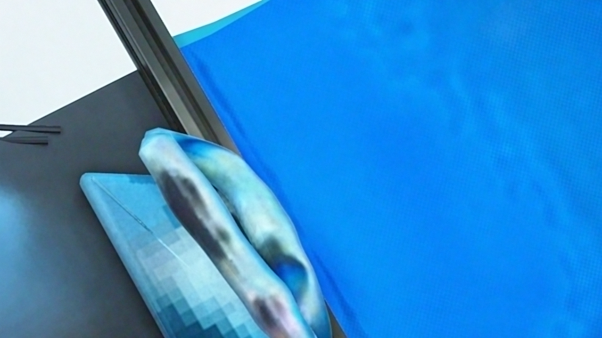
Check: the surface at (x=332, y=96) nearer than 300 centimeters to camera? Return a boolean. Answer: true
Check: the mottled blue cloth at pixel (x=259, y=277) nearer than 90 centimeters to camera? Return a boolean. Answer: false
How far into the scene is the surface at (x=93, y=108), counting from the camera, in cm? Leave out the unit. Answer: 124
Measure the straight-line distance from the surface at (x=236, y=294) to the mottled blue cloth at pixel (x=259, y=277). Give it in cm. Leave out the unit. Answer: 5
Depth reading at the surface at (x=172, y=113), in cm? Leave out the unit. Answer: 123
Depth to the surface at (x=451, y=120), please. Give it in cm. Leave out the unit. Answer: 128
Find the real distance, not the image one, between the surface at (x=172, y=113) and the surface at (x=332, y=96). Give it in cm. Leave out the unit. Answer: 9
